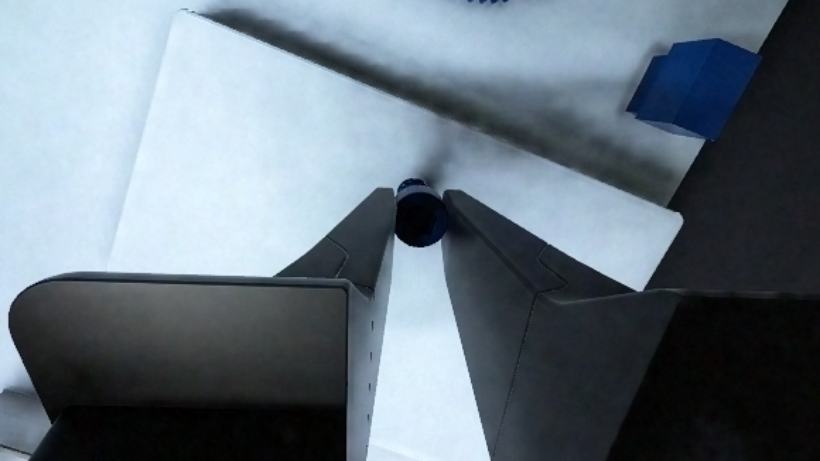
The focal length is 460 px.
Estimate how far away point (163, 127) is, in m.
0.124
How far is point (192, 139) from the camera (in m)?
0.125
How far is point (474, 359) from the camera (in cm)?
8.6
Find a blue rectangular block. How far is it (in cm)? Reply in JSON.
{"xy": [700, 89], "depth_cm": 10.9}
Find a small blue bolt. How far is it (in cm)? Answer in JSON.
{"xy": [424, 202], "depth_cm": 10.1}
